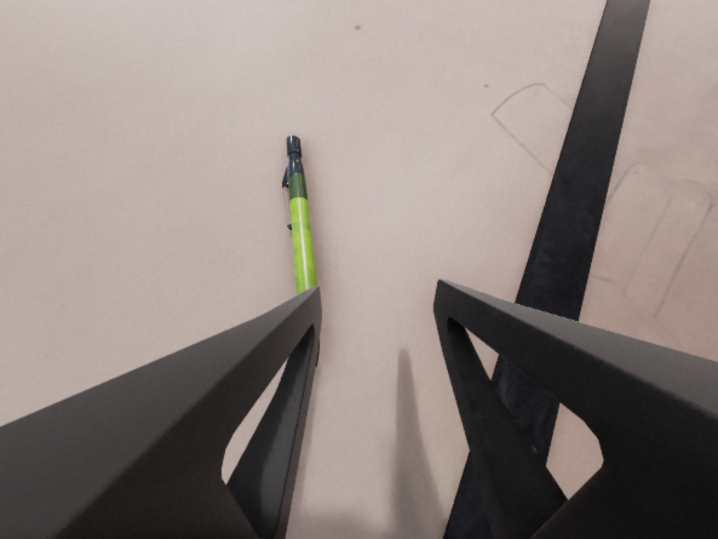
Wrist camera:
If I'm looking through this camera, how far away is the point at 58,228, in centimeters? Leave out the unit.
Answer: 15.9
The green mechanical pencil located at 292,193 from the point at 26,74, distance, in centimeters? Leave out the unit.
Answer: 28.5
Please tell me the depth of the green mechanical pencil located at 292,193 as seen from the camera. Report lengths in centimeters. Leave out the unit.
Answer: 14.5
